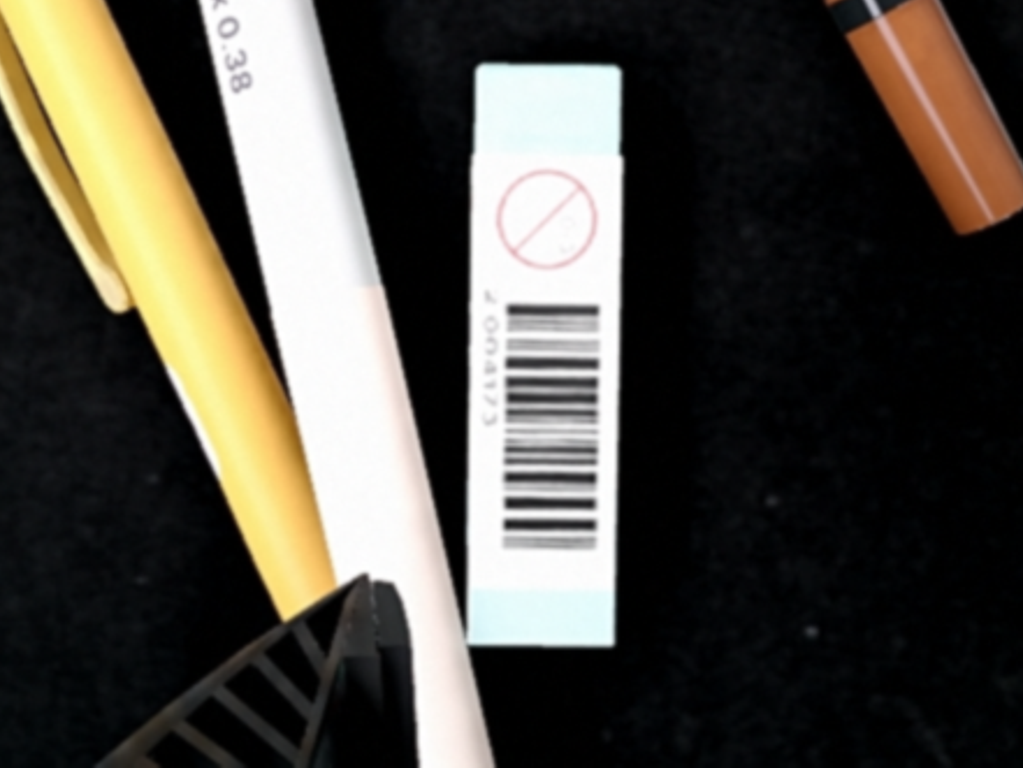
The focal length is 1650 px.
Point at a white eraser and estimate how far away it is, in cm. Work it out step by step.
Position in the image: (574, 300)
Endpoints: (540, 644), (548, 65)
Apparent span = sqrt((548 - 540)^2 + (644 - 65)^2) = 579 px
Real span ≈ 5.9 cm
Distance from the camera = focal length * real span / apparent span = 1650 * 5.9 / 579 = 16.8 cm
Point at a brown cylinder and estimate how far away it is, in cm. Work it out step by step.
Position in the image: (940, 124)
Endpoints: (888, 12), (1003, 217)
Apparent span = sqrt((1003 - 888)^2 + (217 - 12)^2) = 235 px
Real span ≈ 2.5 cm
Distance from the camera = focal length * real span / apparent span = 1650 * 2.5 / 235 = 17.6 cm
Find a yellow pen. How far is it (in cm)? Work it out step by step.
Position in the image: (161, 267)
Endpoints: (76, 249), (192, 195)
Apparent span = sqrt((192 - 76)^2 + (249 - 195)^2) = 128 px
Real span ≈ 1.4 cm
Distance from the camera = focal length * real span / apparent span = 1650 * 1.4 / 128 = 18.0 cm
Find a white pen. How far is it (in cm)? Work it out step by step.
Position in the image: (270, 107)
Endpoints: (218, 75), (324, 49)
Apparent span = sqrt((324 - 218)^2 + (75 - 49)^2) = 109 px
Real span ≈ 1.1 cm
Distance from the camera = focal length * real span / apparent span = 1650 * 1.1 / 109 = 16.7 cm
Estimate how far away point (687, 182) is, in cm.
18.2
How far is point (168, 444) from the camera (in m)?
0.182
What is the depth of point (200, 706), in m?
0.100
